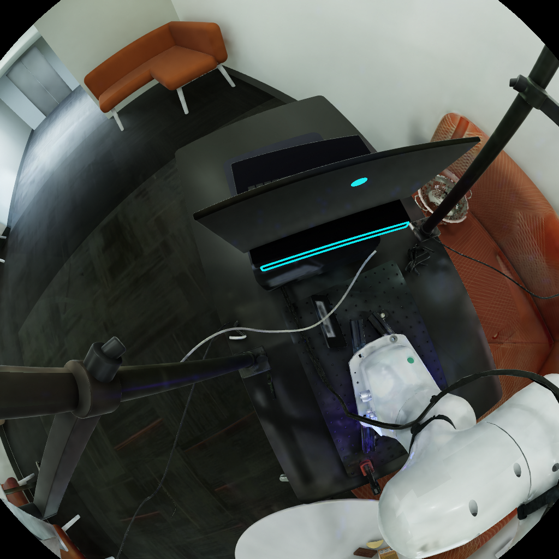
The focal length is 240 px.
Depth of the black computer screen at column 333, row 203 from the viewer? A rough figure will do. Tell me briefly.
0.33 m from the camera.
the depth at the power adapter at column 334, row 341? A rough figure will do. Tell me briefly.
0.49 m.
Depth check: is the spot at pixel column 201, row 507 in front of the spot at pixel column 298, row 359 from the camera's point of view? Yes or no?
no
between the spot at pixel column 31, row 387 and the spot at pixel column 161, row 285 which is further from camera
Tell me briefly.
That would be the spot at pixel column 161, row 285.
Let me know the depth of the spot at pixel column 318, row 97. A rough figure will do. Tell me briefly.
Looks like 0.76 m.
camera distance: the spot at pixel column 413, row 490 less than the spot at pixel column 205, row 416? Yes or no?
yes
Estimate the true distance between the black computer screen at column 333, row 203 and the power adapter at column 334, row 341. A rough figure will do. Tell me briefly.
0.28 m
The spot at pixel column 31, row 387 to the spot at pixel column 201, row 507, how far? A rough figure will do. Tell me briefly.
Looks like 1.77 m.
